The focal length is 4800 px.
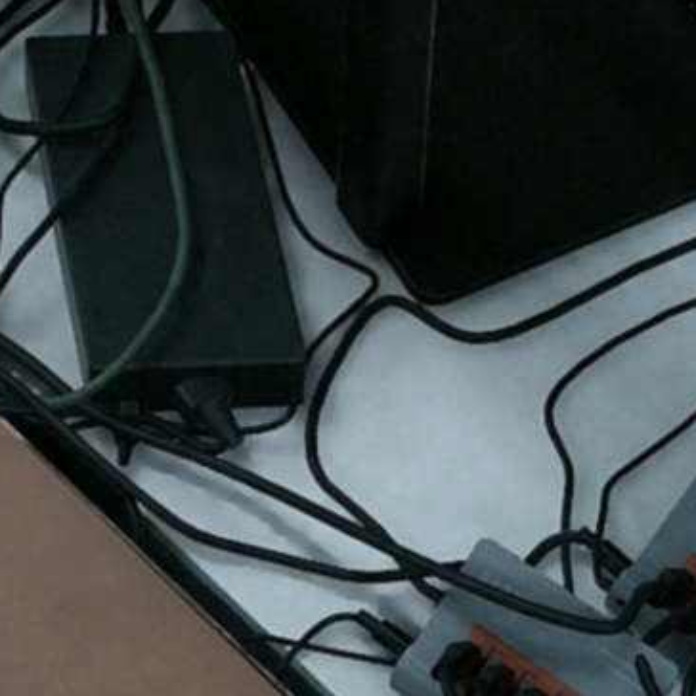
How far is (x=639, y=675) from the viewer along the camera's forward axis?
1711 mm

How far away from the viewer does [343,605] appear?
1790 mm

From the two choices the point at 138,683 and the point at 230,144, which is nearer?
the point at 138,683

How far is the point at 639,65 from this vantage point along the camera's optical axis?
6.370 feet

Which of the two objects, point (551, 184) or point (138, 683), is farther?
point (551, 184)

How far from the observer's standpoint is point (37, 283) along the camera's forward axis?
1873mm

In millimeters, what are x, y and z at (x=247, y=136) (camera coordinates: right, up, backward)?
(-39, 83, -1883)

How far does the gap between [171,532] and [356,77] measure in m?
0.189

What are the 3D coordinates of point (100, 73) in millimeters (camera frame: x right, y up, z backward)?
(-98, 109, -1899)

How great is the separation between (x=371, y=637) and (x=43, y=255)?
0.223 meters

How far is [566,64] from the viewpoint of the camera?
1941 mm

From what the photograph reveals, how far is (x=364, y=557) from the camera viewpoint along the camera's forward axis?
1.803 meters

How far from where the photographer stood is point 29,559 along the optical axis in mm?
1782

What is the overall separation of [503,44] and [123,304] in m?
0.216

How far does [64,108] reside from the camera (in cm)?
187.8

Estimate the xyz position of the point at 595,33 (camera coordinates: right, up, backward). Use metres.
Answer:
(0.101, 0.128, -1.951)

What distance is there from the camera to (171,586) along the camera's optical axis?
1.781 metres

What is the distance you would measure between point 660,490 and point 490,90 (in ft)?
0.651

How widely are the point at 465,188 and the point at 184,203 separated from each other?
0.124 meters

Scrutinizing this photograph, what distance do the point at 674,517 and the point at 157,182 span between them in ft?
0.829
